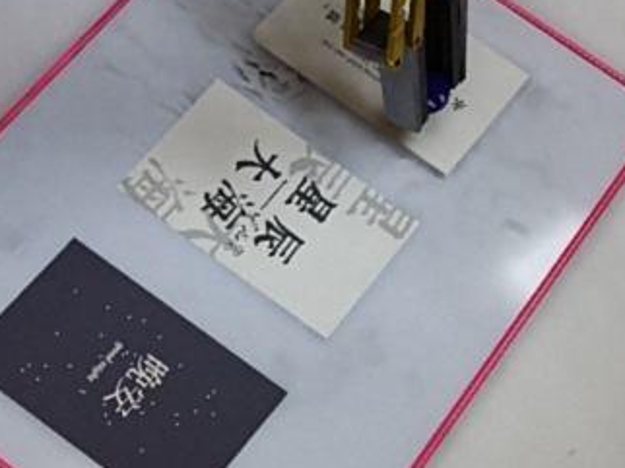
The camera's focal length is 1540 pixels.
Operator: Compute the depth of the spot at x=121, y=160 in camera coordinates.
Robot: Somewhere near 33.8 inches.
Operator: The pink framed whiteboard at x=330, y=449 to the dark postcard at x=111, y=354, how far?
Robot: 4.9 inches or so.
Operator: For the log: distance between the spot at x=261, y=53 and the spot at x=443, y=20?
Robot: The distance is about 4.7 inches.
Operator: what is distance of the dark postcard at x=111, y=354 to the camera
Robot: I'd estimate 31.7 inches.
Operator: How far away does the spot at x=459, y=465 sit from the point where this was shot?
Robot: I'd estimate 32.3 inches.
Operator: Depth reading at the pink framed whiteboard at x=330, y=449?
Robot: Looks like 31.6 inches.
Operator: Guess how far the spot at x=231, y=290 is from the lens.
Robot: Close to 32.9 inches.
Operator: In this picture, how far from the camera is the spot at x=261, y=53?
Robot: It's about 35.7 inches away.
